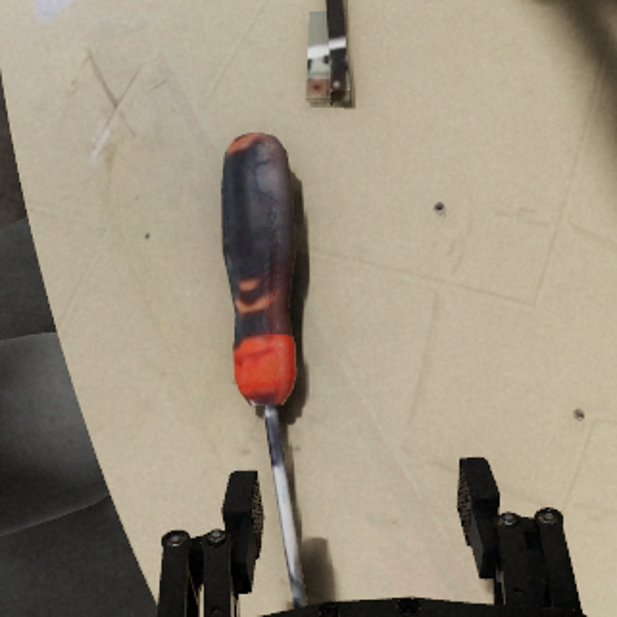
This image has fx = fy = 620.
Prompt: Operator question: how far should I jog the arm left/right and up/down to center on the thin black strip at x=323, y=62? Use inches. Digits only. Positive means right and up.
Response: [-0.4, +4.5]

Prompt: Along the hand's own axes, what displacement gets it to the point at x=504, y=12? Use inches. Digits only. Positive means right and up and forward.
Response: [+3.1, +5.6, +6.6]

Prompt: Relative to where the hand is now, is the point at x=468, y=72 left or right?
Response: right

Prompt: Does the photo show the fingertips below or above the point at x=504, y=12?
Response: below

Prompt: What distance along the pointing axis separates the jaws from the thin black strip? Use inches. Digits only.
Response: 5.8

